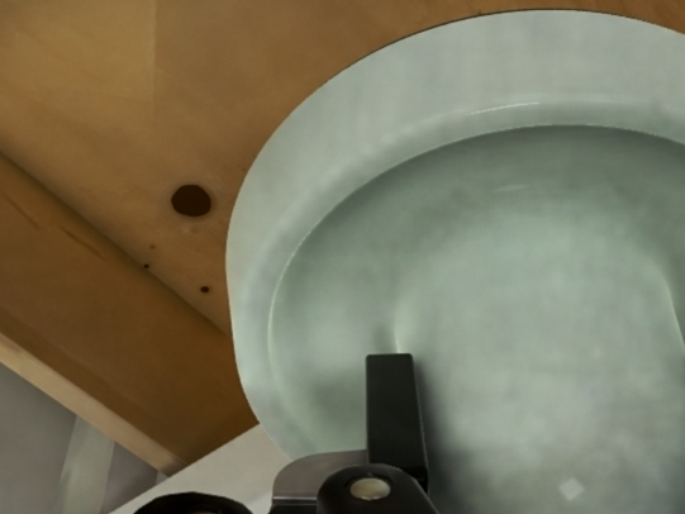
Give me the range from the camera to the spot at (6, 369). Looks like 502 millimetres.
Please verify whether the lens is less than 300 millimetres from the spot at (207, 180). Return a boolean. false
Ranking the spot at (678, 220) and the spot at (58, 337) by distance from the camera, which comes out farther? It would be the spot at (58, 337).
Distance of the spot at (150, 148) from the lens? Looks like 454 millimetres.
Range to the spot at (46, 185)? Close to 466 millimetres.
